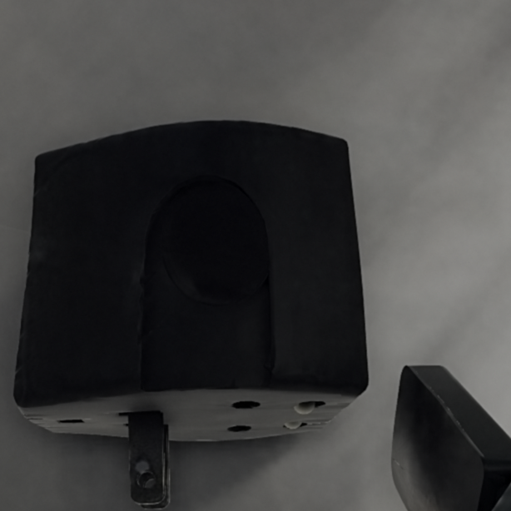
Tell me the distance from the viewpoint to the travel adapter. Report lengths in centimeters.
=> 12.9 cm
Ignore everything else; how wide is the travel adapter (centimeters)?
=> 6.0 cm
